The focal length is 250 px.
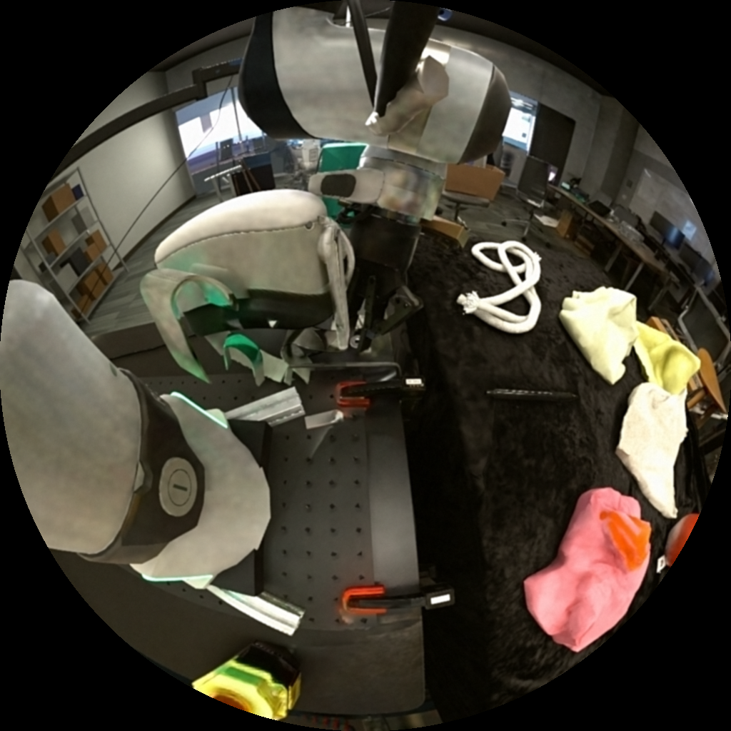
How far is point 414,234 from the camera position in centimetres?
22.6

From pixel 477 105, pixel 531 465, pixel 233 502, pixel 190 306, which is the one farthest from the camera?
pixel 531 465

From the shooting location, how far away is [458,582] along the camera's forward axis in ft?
0.62

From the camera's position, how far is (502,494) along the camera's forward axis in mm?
192

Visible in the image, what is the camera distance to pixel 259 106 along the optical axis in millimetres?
83

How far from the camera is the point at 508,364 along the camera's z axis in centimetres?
27.6

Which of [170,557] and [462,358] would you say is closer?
[170,557]

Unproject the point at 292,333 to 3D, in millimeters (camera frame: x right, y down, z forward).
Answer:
(-79, -35, 263)

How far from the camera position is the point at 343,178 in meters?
0.18

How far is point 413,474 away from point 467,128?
466 mm

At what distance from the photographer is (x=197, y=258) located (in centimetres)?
14.8

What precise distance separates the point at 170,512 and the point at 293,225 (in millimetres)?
182

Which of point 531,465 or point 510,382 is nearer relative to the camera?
point 531,465

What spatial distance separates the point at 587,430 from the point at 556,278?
1.098 ft

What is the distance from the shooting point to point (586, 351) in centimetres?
27.3

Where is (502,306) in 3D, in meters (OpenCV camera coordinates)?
(0.206, -0.089, 0.335)

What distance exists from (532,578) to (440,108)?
0.35 m

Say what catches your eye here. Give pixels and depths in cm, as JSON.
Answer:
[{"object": "pen", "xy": [530, 396], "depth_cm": 24.1}, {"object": "white cloth", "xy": [644, 430], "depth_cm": 17.4}, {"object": "white rope", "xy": [526, 328], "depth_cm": 28.6}, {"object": "pink cloth", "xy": [597, 517], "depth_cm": 12.4}, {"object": "pale green cloth", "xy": [602, 322], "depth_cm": 25.3}]
